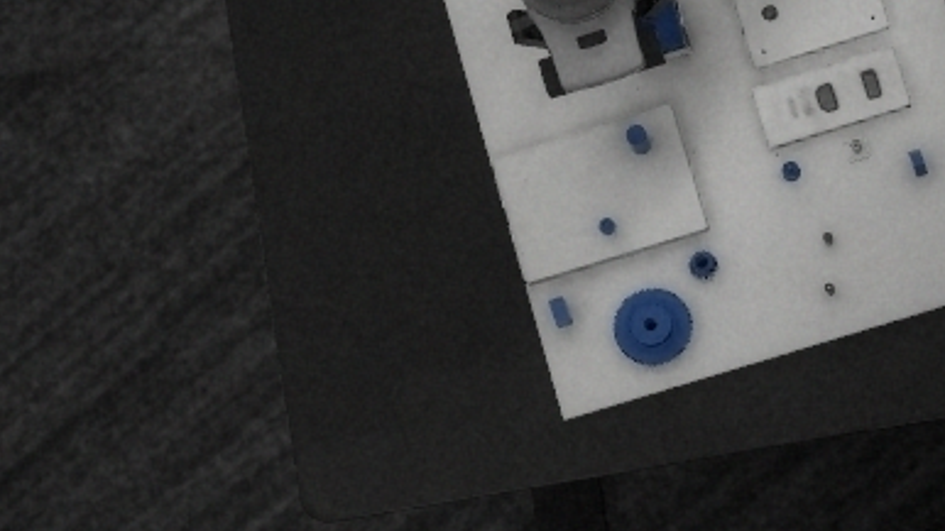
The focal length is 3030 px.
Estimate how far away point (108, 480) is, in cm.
323.8
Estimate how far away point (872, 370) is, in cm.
237.5
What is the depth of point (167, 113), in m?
3.29
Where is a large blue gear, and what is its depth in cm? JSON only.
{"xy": [637, 338], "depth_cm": 238.2}
